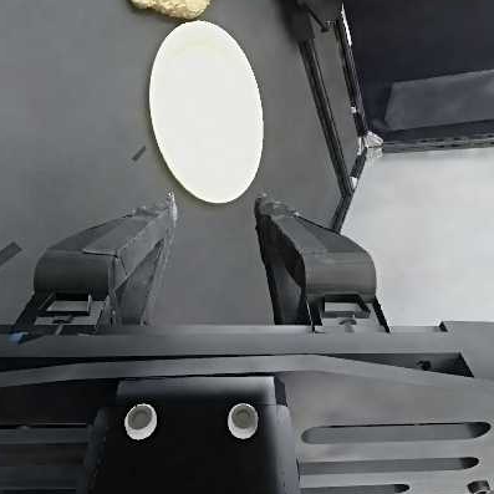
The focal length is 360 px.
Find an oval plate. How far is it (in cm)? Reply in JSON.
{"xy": [199, 121], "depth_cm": 36.2}
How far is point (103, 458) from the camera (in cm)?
4.9
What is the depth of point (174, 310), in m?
0.341
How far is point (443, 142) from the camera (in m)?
0.732
